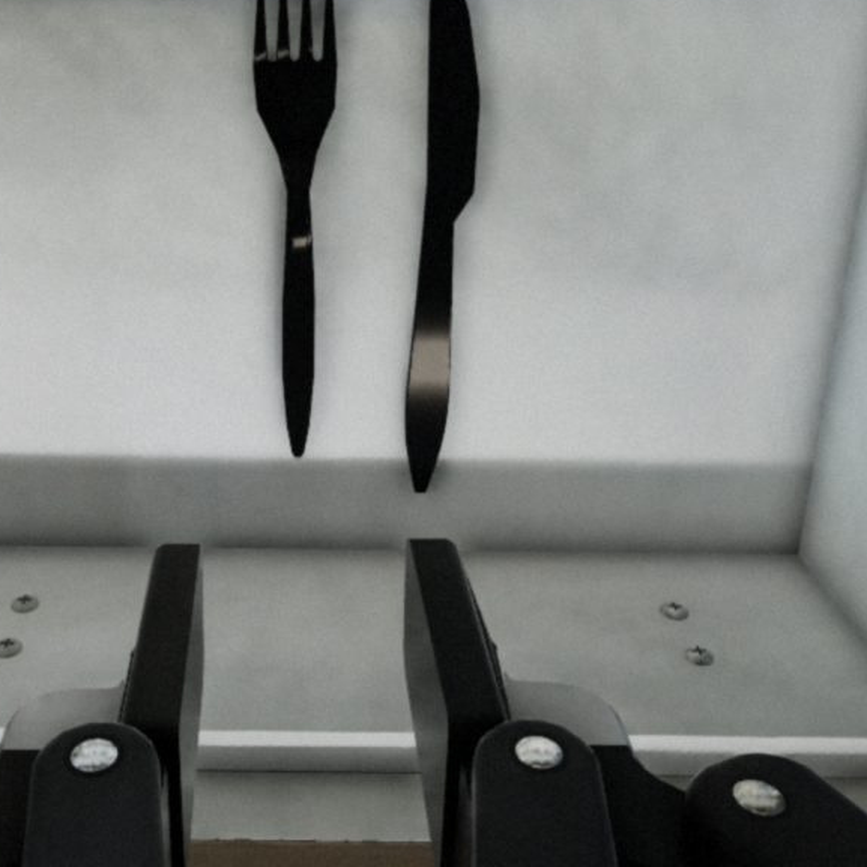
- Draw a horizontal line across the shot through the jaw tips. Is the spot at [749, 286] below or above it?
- Above.
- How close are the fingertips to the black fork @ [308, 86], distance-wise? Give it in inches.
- About 7 in.
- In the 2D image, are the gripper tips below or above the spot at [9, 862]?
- Above.
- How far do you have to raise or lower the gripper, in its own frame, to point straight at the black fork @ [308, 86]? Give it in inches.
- Up by 2 in.
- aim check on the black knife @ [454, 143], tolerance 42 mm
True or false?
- False.
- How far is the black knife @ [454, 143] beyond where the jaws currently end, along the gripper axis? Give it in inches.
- About 7 in.
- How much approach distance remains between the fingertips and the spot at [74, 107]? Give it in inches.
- About 7 in.
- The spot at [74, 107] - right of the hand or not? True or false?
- False.
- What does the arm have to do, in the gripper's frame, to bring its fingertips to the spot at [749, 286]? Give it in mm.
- Right by 135 mm; down by 15 mm; forward by 185 mm.
